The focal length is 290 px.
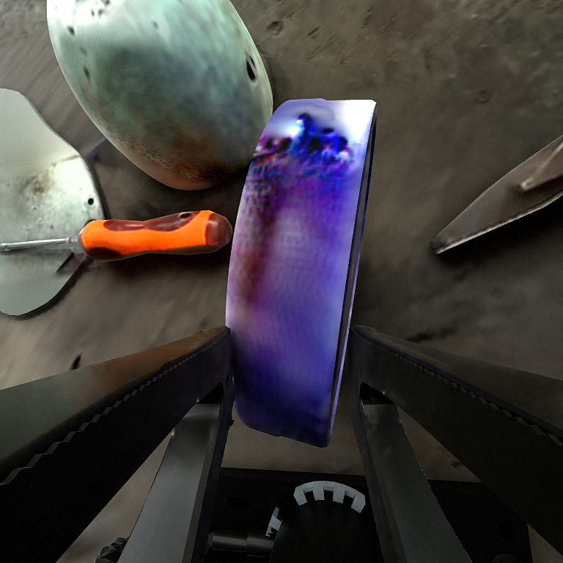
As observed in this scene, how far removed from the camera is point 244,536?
0.548 feet

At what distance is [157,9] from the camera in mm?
127

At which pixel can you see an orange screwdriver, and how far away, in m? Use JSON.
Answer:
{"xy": [169, 239], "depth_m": 0.189}

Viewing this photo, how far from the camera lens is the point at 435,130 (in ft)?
0.61

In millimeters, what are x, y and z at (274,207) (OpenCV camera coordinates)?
(-2, -16, 64)

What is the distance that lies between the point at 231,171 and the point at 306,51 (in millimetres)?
101

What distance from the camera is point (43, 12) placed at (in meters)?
0.26

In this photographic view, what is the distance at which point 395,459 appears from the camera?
0.05 meters

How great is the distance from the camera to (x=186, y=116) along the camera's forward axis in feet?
0.51

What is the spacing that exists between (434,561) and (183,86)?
0.604 ft

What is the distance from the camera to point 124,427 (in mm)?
25

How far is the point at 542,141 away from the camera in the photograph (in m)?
0.17

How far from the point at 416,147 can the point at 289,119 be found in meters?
0.15

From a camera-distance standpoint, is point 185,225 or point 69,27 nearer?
point 69,27

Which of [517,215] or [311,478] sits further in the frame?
[311,478]

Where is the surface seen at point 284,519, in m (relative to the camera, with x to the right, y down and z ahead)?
(0.002, 0.132, 0.163)

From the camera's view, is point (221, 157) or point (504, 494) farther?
point (221, 157)

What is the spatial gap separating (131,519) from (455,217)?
0.981 feet
